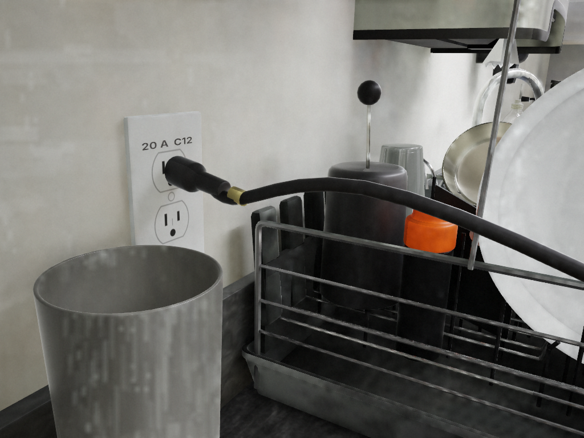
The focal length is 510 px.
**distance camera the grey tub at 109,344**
20.5 cm.

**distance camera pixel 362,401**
39.2 cm.

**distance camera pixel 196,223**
38.4 cm.

